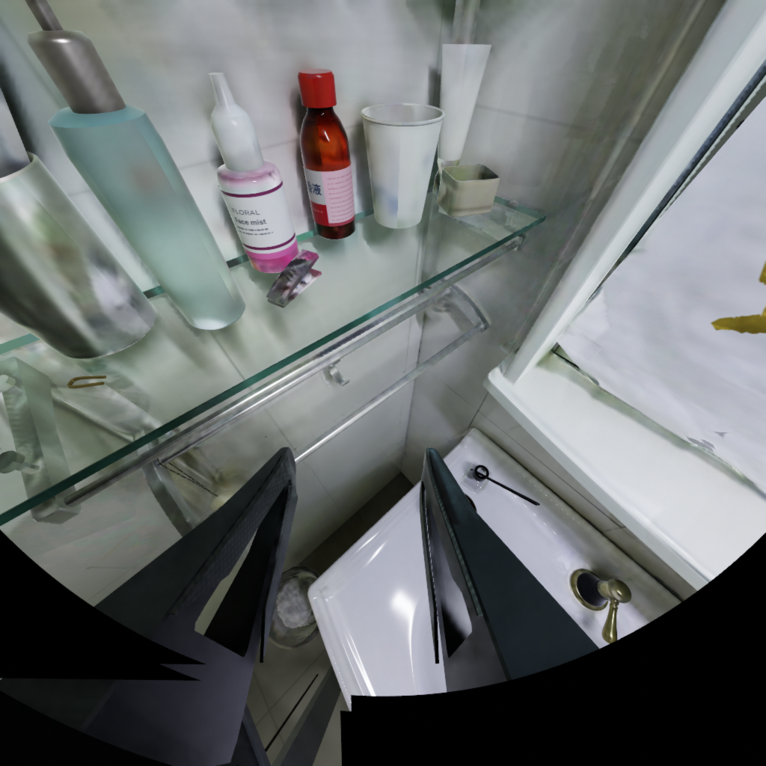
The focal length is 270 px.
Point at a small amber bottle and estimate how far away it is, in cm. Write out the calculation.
Pixel: (323, 187)
Edge pixels: (305, 175), (351, 169)
Apparent size = √((351 - 305)² + (175 - 169)²) = 46 px
Real size ≈ 3.8 cm
Distance = focal length × real size / apparent size = 270 × 3.8 / 46 = 22.3 cm
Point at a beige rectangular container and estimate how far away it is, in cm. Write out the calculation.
Pixel: (466, 191)
Edge pixels: (439, 191), (496, 191)
Apparent size = 496 - 439 = 57 px
Real size ≈ 5.8 cm
Distance = focal length × real size / apparent size = 270 × 5.8 / 57 = 27.5 cm
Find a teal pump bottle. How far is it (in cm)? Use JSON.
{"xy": [145, 164], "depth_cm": 12.1}
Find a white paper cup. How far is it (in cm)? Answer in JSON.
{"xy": [393, 176], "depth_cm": 23.6}
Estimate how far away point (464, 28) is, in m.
0.26
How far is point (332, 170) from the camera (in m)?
0.22
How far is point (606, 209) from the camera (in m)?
0.19
